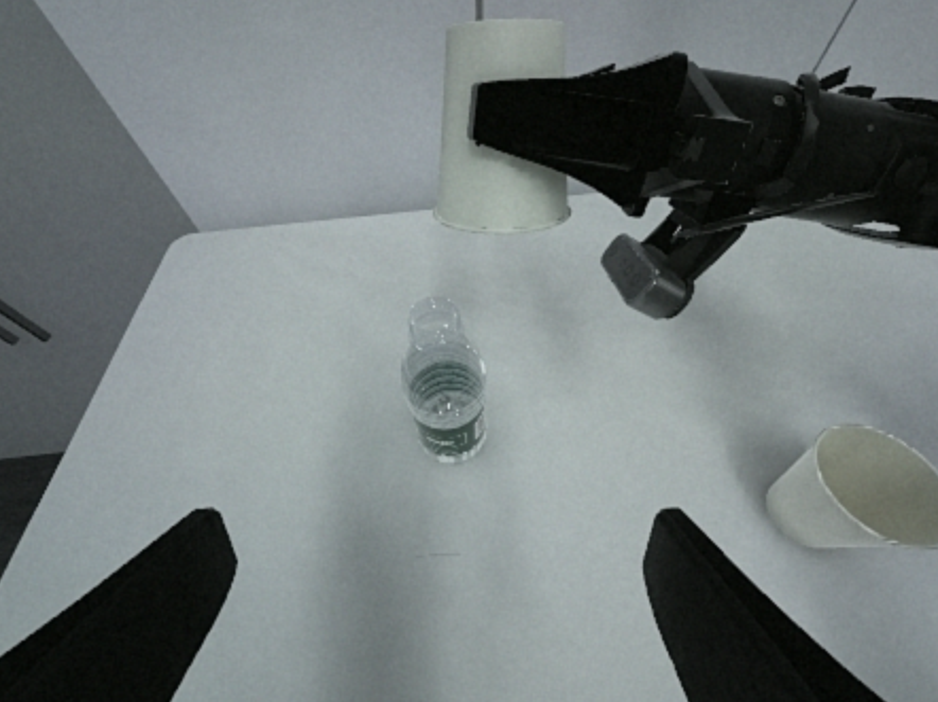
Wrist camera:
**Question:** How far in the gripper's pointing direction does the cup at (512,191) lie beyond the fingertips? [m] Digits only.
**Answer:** 0.133

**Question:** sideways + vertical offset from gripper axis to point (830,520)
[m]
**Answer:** right: 0.237 / down: 0.132

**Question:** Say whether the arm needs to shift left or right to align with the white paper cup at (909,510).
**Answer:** right

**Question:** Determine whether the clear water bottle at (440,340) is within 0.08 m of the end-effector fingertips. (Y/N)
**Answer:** N.

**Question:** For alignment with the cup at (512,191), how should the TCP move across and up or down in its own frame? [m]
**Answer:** right: 0.026 / up: 0.063

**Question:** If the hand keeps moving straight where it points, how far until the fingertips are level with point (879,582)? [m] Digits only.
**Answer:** 0.116

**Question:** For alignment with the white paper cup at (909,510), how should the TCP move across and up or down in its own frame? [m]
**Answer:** right: 0.295 / down: 0.132

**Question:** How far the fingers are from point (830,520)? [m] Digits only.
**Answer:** 0.294

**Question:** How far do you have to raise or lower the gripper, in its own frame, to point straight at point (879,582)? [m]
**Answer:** down: 0.196

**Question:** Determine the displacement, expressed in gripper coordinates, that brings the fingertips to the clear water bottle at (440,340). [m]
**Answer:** left: 0.010 / down: 0.015 / forward: 0.137

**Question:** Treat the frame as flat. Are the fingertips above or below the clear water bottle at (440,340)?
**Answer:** Below.

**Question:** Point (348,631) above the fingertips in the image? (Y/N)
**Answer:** N.

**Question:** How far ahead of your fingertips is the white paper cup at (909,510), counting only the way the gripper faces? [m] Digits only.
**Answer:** 0.123

